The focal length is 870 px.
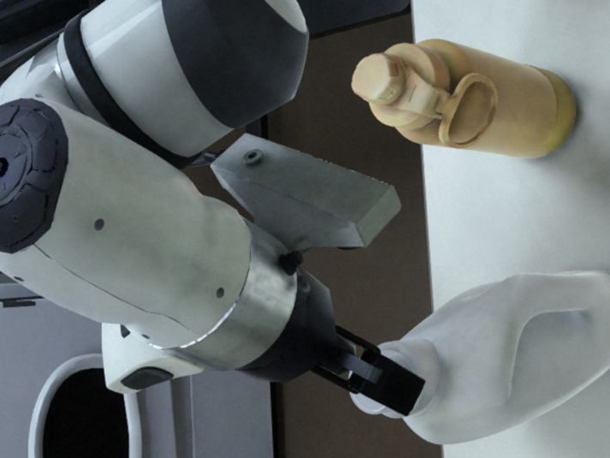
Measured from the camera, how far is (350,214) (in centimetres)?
50.0

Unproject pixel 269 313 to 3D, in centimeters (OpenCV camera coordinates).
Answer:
(-1.9, 4.6, 48.5)

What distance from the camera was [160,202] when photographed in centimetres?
41.7

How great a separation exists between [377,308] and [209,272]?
1782 mm

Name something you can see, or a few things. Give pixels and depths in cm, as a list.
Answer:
- translucent plastic jug (476, 384): 66.5 cm
- yellow water bottle (469, 101): 71.6 cm

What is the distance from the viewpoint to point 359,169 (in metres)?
2.250

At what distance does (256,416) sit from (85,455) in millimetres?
523

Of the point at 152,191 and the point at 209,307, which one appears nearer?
the point at 152,191

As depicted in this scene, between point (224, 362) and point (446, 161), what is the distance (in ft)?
1.741

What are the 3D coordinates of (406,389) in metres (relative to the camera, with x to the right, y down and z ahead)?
(0.066, 0.104, 0.563)

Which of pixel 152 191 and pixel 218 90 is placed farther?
pixel 218 90

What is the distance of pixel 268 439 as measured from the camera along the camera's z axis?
92.86 inches

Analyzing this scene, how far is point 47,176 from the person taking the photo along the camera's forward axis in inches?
15.05

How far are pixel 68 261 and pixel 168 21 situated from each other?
0.421 feet

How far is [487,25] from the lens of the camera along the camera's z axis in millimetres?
926

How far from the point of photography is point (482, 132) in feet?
2.359

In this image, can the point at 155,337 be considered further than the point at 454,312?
No

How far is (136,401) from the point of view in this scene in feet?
6.652
